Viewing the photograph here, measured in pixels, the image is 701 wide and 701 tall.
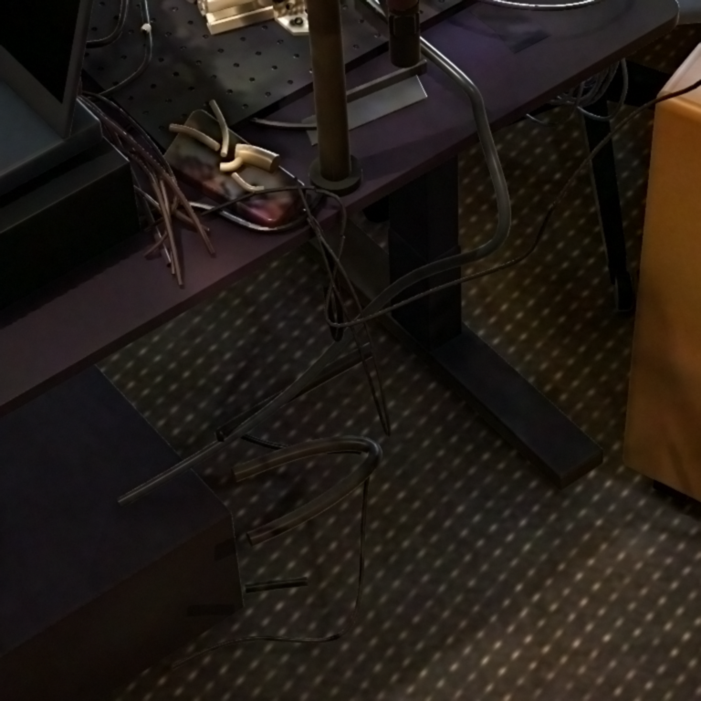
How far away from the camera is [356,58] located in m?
2.234

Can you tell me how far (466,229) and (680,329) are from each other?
1.995ft

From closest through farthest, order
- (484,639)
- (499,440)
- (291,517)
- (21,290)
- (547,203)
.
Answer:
(21,290), (291,517), (484,639), (499,440), (547,203)

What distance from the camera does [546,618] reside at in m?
2.647

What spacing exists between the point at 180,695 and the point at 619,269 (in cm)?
76.0

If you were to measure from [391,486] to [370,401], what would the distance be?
13.0cm

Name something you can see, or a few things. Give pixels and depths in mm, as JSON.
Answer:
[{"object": "cord", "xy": [309, 220], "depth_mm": 2111}]

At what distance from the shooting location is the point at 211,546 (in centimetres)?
255.0

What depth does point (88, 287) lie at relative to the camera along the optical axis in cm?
207.6

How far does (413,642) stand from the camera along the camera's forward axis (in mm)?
2633

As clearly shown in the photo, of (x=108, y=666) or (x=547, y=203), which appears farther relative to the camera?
(x=547, y=203)

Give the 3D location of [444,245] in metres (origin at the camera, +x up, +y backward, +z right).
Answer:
(0.120, -2.734, 0.108)

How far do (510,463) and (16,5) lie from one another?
1005 millimetres

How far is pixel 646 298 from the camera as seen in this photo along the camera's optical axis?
8.115ft

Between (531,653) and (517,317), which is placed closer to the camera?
(531,653)

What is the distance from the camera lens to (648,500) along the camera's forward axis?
2746 millimetres

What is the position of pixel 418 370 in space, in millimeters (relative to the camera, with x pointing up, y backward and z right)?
(-24, -2886, 82)

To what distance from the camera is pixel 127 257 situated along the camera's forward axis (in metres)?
2.097
